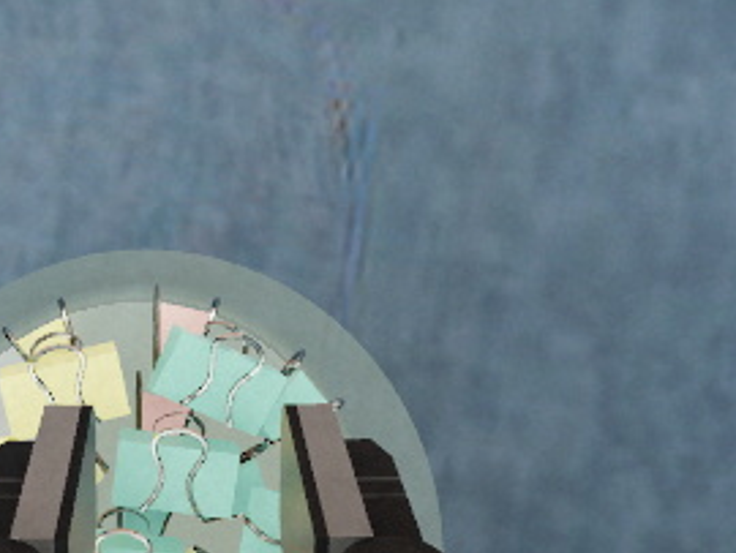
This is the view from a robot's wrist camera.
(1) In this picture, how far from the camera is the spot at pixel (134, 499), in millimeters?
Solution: It's roughly 232mm from the lens.
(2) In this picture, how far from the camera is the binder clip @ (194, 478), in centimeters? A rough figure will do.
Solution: Roughly 23cm from the viewpoint.
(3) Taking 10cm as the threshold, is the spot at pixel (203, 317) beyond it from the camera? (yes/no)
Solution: Yes
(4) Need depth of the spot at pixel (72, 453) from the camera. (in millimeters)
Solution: Its depth is about 167mm.
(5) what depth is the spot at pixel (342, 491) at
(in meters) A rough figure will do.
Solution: Roughly 0.16m.
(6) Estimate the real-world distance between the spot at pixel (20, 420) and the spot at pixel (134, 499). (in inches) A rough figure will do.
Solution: The distance is about 1in.
